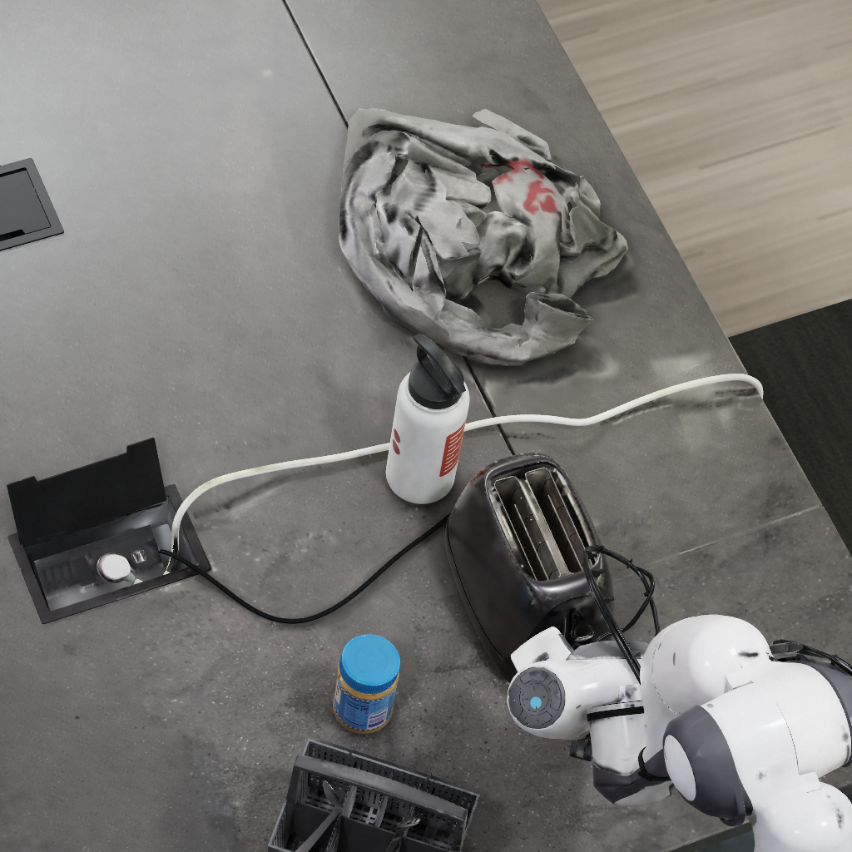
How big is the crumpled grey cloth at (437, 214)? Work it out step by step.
True size ≈ 36.7 cm
Opposite edges: (342, 168), (581, 286)
Apparent size = sqrt((581 - 342)^2 + (286 - 168)^2) = 267 px
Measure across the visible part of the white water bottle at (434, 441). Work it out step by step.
True size ≈ 9.0 cm
Opposite edges: (391, 434), (460, 446)
Apparent size = sqrt((460 - 391)^2 + (446 - 434)^2) = 70 px
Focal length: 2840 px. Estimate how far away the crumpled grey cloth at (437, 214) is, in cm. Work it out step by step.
Distance = focal length * true size / apparent size = 2840 * 36.7 / 267 = 390.4 cm
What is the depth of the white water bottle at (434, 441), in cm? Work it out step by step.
Distance = focal length * true size / apparent size = 2840 * 9.0 / 70 = 365.1 cm
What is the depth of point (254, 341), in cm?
381.6
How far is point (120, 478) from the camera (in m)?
3.63
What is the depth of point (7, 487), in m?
3.57
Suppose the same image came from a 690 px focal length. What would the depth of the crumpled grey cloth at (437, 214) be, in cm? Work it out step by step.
Distance = focal length * true size / apparent size = 690 * 36.7 / 267 = 94.8 cm
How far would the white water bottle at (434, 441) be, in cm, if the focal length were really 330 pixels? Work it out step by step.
Distance = focal length * true size / apparent size = 330 * 9.0 / 70 = 42.4 cm
